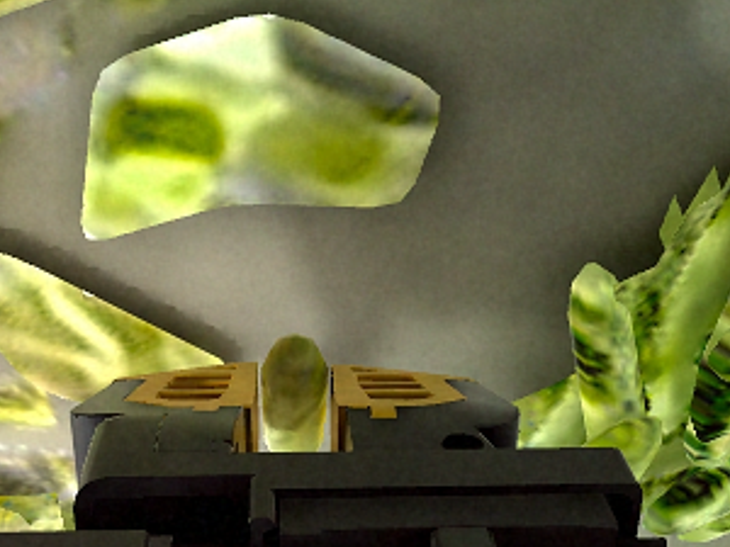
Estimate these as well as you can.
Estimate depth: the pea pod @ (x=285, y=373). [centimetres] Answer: 19.7 centimetres
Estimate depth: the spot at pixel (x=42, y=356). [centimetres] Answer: 23.7 centimetres
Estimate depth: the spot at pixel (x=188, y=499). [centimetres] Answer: 13.7 centimetres
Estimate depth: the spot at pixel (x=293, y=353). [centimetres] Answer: 19.4 centimetres
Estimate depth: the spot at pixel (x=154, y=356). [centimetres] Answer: 23.8 centimetres
